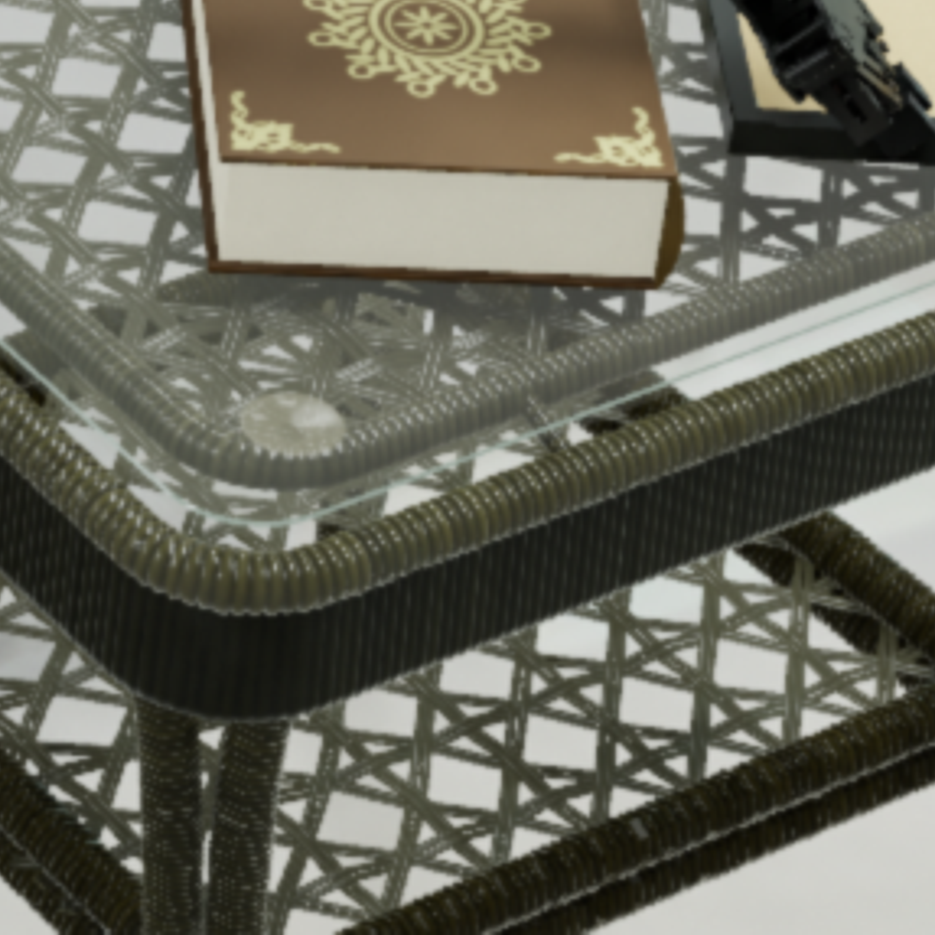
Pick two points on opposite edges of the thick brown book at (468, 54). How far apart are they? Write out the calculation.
Physical size ≈ 16.5 cm
Edges: (185, 43), (654, 62)
Size in pixels = √((654 − 185)² + (62 − 43)²) = 469 px
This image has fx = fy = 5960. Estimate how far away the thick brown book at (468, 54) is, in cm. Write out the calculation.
Distance from the camera = focal length × physical size / size in pixels = 5960 × 16.5 / 469 = 209.7 cm
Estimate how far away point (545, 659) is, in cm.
232.9
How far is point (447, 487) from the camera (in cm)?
242.2
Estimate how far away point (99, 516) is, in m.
1.834
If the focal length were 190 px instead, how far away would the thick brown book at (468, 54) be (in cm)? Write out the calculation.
Distance from the camera = focal length × physical size / size in pixels = 190 × 16.5 / 469 = 6.7 cm
